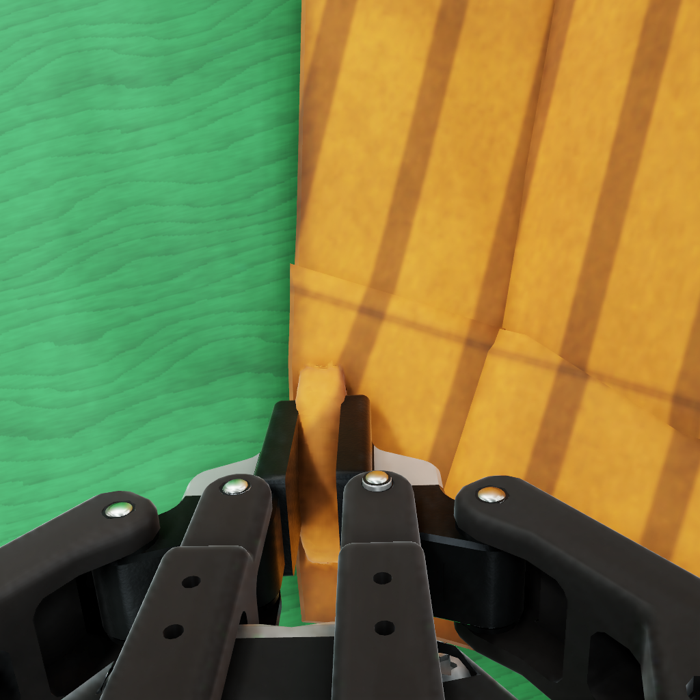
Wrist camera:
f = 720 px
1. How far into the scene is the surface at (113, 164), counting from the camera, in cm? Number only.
18.2
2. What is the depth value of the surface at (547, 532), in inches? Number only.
4.1
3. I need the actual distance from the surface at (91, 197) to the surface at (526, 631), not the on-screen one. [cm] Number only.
14.2
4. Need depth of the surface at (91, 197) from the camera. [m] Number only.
0.182
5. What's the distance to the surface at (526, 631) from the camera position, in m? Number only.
0.117
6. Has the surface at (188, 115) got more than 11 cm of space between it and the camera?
yes
